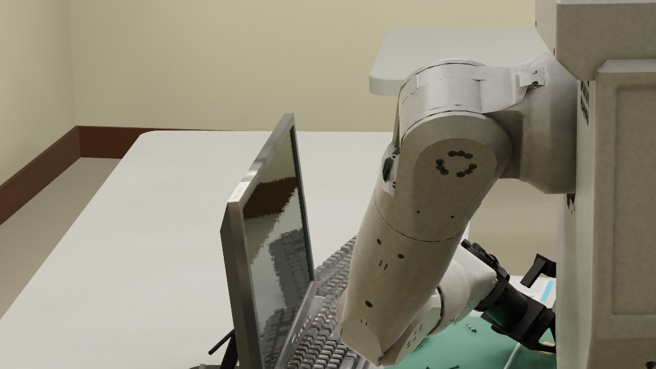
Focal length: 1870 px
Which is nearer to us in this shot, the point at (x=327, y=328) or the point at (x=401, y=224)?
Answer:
The point at (x=401, y=224) is closest.
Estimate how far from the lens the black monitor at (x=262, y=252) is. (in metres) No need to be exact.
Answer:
Close to 2.6 m.
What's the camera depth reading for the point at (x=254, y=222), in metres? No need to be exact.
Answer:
2.5 m.
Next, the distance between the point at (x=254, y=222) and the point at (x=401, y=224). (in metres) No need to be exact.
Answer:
Somewhere around 0.5 m.
